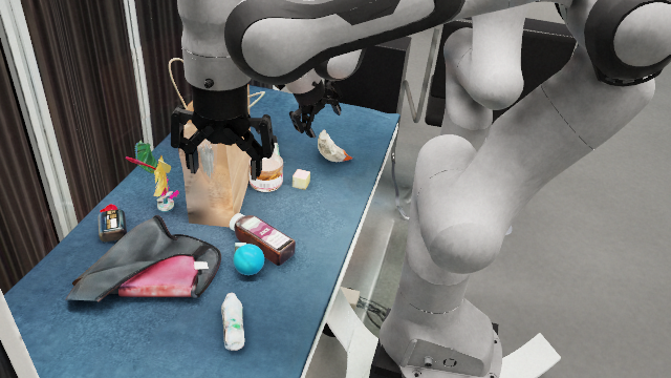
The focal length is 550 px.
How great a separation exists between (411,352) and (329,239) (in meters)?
0.375

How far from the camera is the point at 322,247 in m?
1.224

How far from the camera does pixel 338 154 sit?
1453 mm

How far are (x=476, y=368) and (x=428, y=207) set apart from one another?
352mm

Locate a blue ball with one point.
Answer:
(243, 259)

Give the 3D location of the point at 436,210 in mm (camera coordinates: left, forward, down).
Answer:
(-136, 744, 29)

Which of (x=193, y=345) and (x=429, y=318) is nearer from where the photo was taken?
(x=429, y=318)

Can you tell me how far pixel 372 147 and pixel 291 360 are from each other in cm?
73.8

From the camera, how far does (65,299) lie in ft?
3.361

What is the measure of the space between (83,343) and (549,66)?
169.6 cm

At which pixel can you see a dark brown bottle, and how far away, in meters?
(249, 231), 1.182 meters

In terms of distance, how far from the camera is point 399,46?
9.579 feet

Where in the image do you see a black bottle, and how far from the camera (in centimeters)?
(107,232), 116.9 centimeters

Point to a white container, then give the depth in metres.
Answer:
[236, 321], 1.006 metres

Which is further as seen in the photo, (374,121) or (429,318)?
(374,121)

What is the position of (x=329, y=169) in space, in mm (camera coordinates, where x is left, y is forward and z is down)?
(15, 1462, -51)

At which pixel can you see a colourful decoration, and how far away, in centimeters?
(145,161), 121.1 centimeters

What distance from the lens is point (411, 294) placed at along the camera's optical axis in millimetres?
896

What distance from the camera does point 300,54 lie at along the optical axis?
0.588 meters

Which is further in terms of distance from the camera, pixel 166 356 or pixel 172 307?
pixel 172 307

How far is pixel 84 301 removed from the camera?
105.6cm

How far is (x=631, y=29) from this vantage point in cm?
55.7
